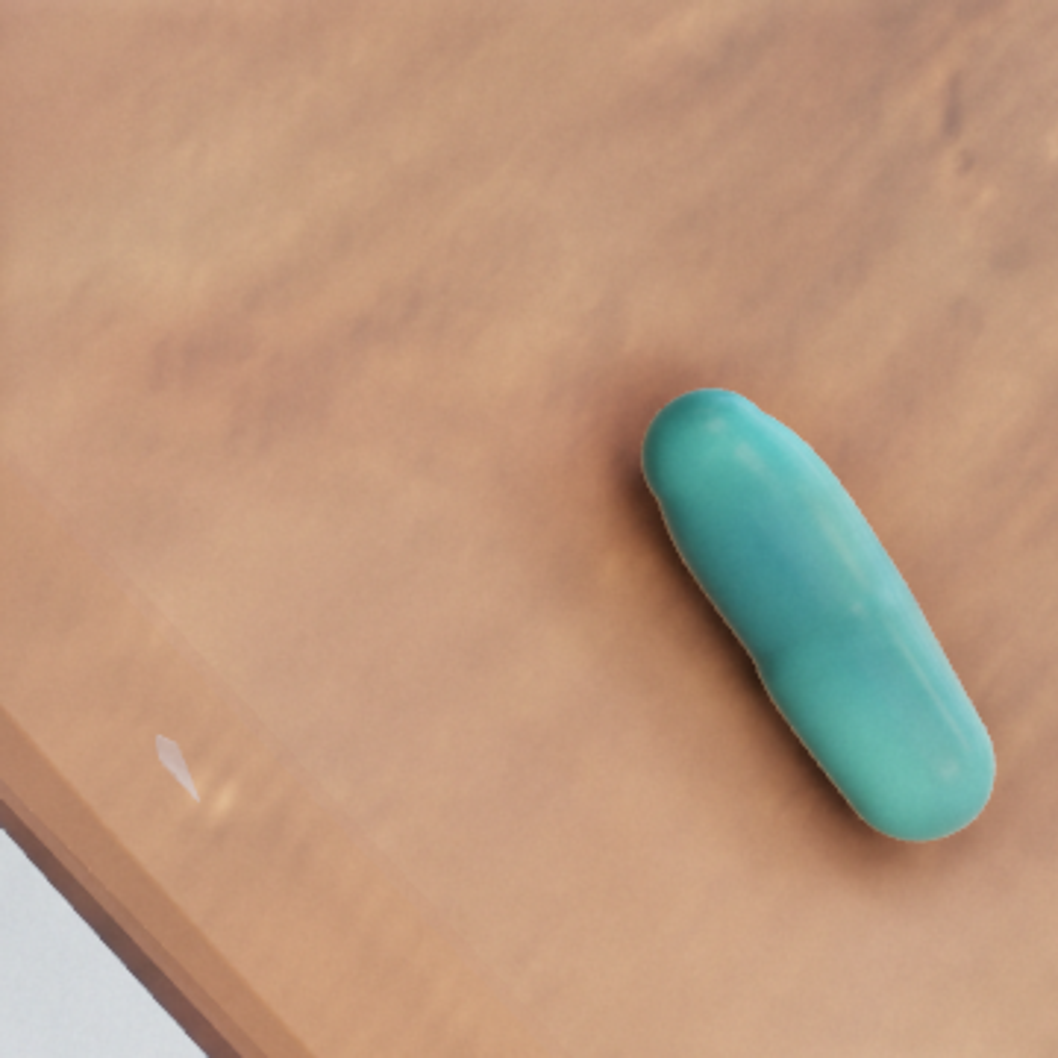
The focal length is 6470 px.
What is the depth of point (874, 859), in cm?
90.1
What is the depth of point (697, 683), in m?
0.897
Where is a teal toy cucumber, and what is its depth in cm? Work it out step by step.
Location: (877, 650)
Opposite edges: (681, 395), (960, 831)
Span in the image = √((960 - 681)² + (831 - 395)²) = 518 px
Physical span ≈ 7.1 cm
Distance = focal length · physical span / span in the image = 6470 · 7.1 / 518 = 88.7 cm
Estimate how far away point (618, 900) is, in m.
0.878
